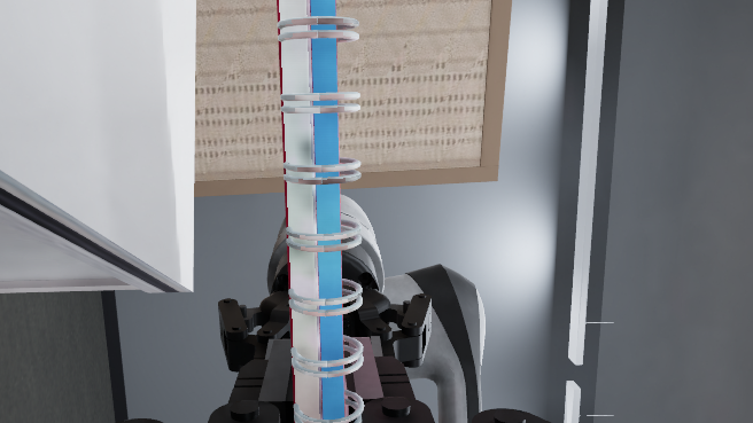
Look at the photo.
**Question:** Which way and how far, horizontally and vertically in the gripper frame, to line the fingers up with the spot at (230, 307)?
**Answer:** Left: 6 centimetres; down: 6 centimetres.

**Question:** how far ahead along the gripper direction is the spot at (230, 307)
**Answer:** Approximately 25 centimetres.

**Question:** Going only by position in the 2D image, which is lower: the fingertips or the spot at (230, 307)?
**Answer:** The fingertips.

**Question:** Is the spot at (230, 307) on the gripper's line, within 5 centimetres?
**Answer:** No.

